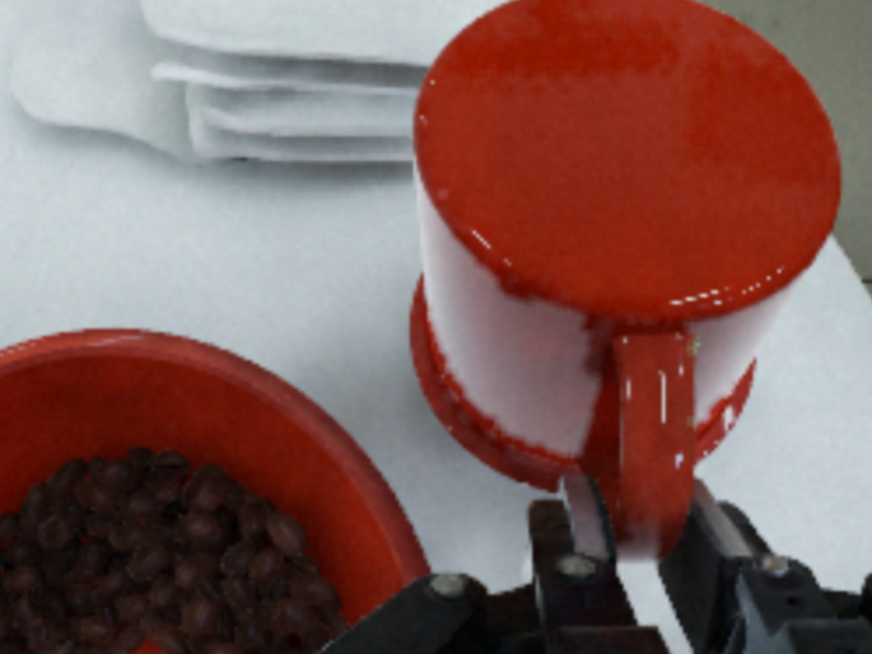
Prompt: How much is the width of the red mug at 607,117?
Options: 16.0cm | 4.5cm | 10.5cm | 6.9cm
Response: 6.9cm

